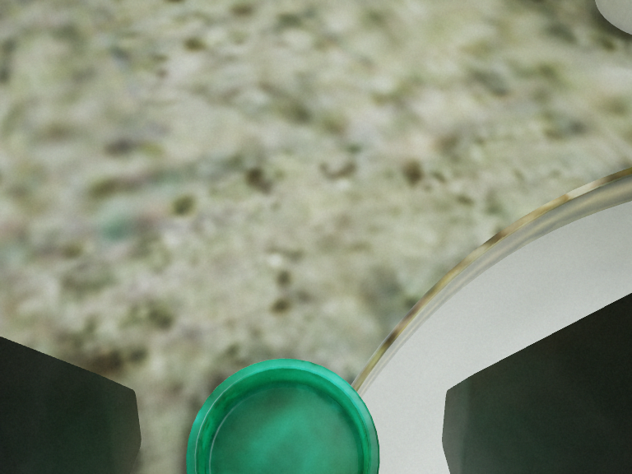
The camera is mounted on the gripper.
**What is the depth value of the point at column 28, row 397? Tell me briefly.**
Somewhere near 2.8 in.

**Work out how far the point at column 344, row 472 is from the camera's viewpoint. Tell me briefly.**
About 4.4 in.

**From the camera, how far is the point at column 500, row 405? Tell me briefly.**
3.1 in.

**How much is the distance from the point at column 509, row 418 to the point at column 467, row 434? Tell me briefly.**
Roughly 0.7 in.

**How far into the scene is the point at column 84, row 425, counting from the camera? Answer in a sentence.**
Its depth is about 3.4 in.

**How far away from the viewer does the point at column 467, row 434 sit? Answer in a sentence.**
Its depth is about 3.7 in.

